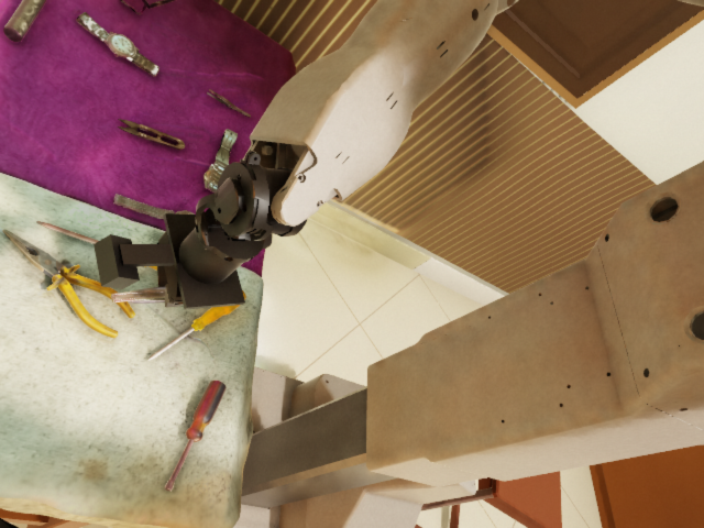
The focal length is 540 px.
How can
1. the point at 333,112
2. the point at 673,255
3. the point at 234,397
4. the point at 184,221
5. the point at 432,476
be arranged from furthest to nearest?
1. the point at 432,476
2. the point at 234,397
3. the point at 184,221
4. the point at 673,255
5. the point at 333,112

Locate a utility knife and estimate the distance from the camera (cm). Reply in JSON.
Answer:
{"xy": [132, 297], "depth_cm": 58.4}

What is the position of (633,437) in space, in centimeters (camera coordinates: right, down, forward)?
(29.9, 18.4, 58.3)

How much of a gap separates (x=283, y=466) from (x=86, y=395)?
1.645 ft

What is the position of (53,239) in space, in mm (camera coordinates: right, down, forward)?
(-345, -29, 620)

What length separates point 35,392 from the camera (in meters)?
0.543

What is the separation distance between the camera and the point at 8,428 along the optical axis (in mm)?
514

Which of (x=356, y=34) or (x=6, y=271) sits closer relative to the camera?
(x=356, y=34)

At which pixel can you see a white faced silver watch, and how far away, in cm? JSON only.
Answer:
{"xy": [119, 47], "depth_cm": 78.9}

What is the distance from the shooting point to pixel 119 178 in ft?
2.339

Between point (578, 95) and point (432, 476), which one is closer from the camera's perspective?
point (432, 476)

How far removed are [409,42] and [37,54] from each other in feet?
1.725

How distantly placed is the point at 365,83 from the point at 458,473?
0.573 meters

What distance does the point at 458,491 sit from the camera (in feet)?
3.445

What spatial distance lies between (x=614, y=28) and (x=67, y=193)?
4.367ft

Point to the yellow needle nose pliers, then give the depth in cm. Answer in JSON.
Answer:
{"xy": [61, 276], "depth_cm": 59.2}

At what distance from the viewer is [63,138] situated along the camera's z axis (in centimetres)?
68.6

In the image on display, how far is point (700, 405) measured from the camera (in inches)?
19.64

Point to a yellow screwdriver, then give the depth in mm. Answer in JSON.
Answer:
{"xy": [205, 318], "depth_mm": 684}

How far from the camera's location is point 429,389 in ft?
2.436

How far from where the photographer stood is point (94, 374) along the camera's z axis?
586mm
